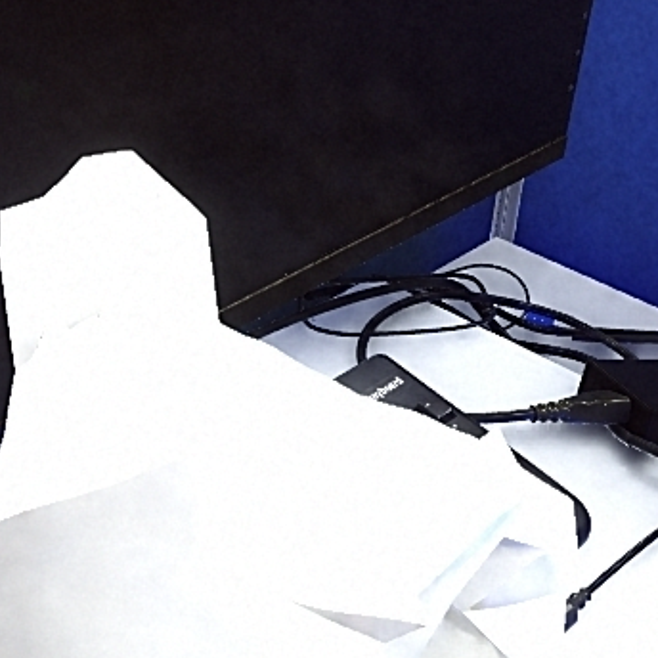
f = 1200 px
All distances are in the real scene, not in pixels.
Distance, pixel (349, 178) to pixel (607, 77)? Round it. Reply in plain English. -> Looks like 16 inches.
Not the pixel distance, the real one: how far is pixel (655, 238) from pixel (599, 561)? Round it. Reply in plain English. -> ~14 inches
What's the camera's distance to pixel (655, 238)? Round it. Reply in plain English. -> I'd say 36 inches.
How far does pixel (159, 341) lie from the point of view of this shot? Round it. Reply in plain English. -> Around 4 inches.
distance camera pixel (349, 178)
Round it. Reply in plain English. -> Estimated at 21 inches.
How far away does pixel (444, 21) sit from the point where this was shot? Round it. Reply in plain English. -> I'd say 22 inches.
Between pixel (599, 561) and pixel (607, 77), what's closest to the camera? Reply in plain English. -> Pixel (599, 561), it seems.
So how far is pixel (444, 21) from pixel (159, 341)? Round it. Reply in plain English. -> I get 19 inches.
